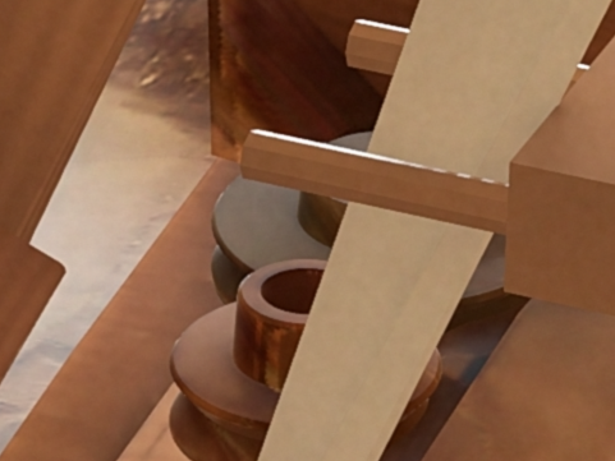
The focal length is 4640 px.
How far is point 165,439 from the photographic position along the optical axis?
2.167 metres

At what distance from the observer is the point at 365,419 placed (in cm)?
166.9

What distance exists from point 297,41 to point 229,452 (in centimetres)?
31.3

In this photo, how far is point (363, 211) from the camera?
1665 mm

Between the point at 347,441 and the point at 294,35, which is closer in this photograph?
the point at 347,441

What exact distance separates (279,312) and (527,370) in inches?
4.92

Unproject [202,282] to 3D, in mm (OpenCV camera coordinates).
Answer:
(-52, 26, 2322)

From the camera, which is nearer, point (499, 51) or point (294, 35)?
point (499, 51)

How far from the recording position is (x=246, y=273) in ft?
7.202

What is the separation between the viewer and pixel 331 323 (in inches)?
66.41

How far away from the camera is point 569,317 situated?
84.48 inches

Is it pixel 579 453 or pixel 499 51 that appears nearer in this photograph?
pixel 499 51

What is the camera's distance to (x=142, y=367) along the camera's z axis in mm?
2250

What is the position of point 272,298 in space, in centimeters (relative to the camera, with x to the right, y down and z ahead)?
(-1.6, 3.1, 209.0)

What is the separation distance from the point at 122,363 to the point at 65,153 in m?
0.634

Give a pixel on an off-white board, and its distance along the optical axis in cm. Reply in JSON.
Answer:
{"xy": [380, 291], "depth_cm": 166.6}

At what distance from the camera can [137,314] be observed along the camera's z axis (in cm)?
229.3

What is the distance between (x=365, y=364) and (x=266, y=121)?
664mm
